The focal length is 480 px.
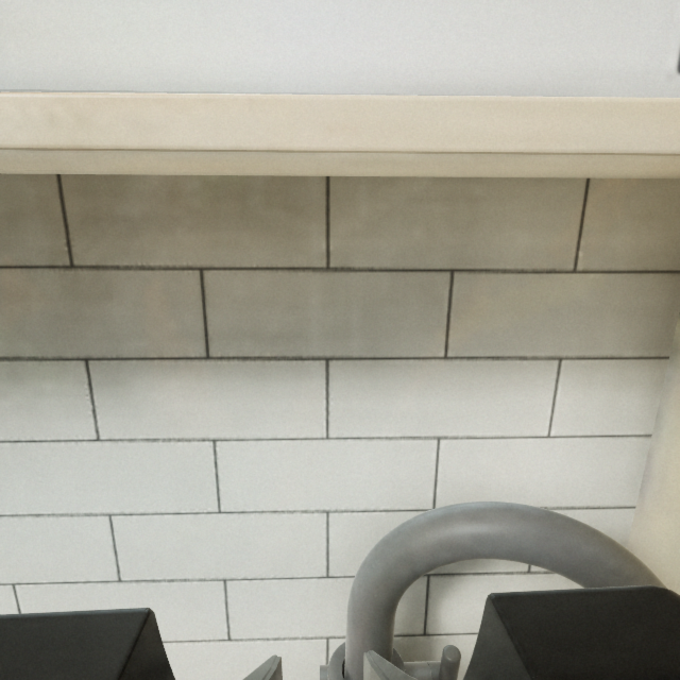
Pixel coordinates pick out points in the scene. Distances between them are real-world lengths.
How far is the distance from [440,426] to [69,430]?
0.159 meters

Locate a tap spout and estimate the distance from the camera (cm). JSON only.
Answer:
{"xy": [483, 527], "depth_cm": 16.8}

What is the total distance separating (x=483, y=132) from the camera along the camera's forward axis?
0.081 m

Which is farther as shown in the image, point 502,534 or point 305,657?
point 305,657

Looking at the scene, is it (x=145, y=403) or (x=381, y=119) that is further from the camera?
(x=145, y=403)

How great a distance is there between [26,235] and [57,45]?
0.402 feet

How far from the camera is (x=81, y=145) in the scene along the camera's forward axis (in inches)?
3.13

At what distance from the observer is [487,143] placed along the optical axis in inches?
3.20

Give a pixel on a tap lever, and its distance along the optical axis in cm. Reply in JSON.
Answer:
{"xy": [451, 663], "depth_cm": 20.5}

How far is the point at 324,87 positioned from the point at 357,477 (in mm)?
169

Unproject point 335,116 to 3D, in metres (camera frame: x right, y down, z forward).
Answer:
(-0.001, -0.037, 0.079)

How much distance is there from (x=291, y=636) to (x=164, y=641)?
2.49 inches

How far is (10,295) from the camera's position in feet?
0.619

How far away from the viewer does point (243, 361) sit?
20.0 cm

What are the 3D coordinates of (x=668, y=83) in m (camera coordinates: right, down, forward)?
(0.060, -0.047, 0.088)

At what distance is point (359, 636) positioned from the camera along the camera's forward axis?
19.5cm

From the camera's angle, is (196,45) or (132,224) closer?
(196,45)

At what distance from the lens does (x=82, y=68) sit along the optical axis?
0.084 m

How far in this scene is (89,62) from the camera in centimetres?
8.3
